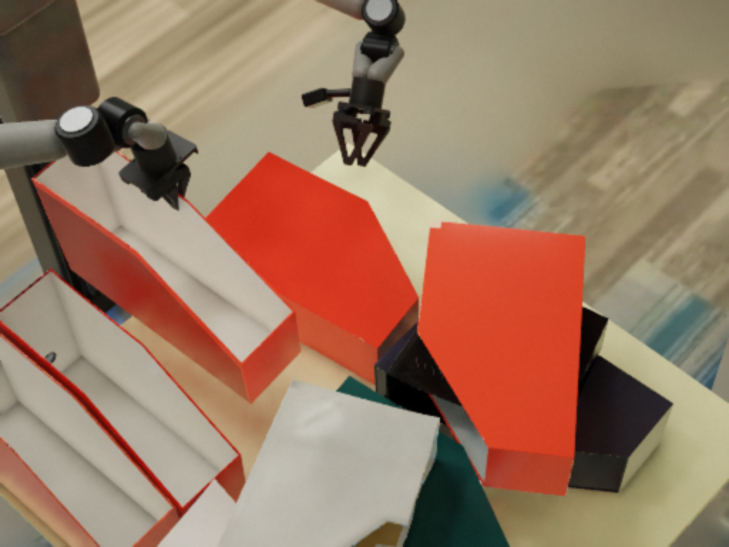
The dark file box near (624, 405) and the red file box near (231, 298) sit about 63cm from each other.
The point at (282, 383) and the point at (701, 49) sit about 202cm from each other.
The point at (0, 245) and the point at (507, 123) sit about 137cm from each other.
